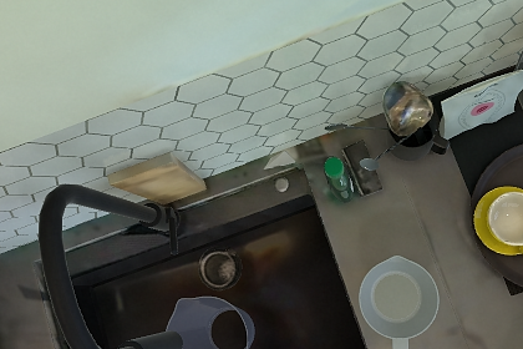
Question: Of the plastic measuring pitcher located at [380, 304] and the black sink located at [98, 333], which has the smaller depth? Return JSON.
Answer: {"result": "plastic measuring pitcher"}

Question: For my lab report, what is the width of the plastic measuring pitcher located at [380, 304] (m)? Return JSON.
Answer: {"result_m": 0.13}

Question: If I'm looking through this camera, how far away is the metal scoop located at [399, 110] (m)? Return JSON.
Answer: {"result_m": 1.15}

